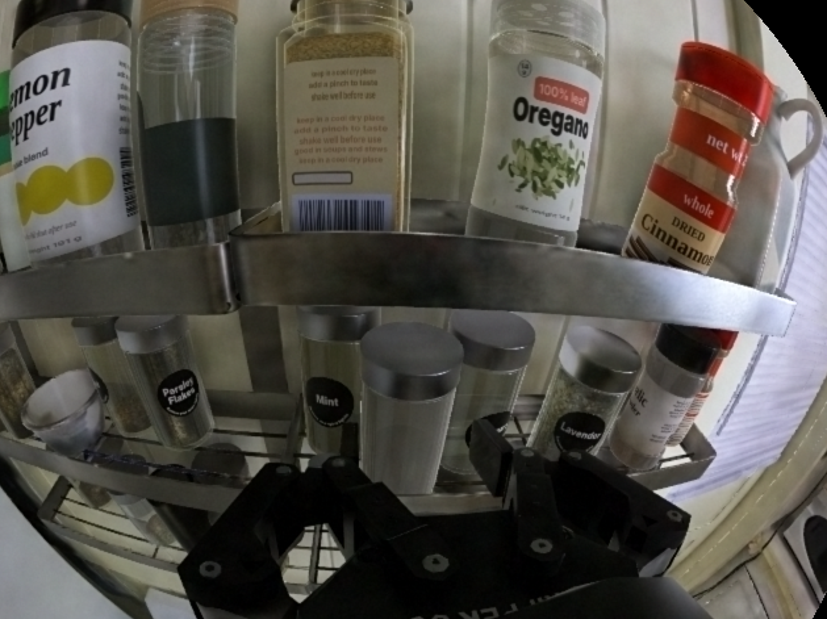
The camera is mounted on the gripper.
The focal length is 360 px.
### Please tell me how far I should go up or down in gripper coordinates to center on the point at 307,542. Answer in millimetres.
205 millimetres down.

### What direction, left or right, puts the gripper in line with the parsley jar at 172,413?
Left.

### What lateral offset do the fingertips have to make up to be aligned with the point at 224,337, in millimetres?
113 millimetres to the left.

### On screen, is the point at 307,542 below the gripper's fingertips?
Yes.

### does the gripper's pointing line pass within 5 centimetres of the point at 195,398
No.

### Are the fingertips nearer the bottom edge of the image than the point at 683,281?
Yes.

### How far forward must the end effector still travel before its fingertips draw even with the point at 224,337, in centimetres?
Approx. 6.8 centimetres.

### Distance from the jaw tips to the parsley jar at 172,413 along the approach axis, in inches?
Approx. 1.1 inches.

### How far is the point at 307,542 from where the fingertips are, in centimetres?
Approx. 26.8 centimetres.

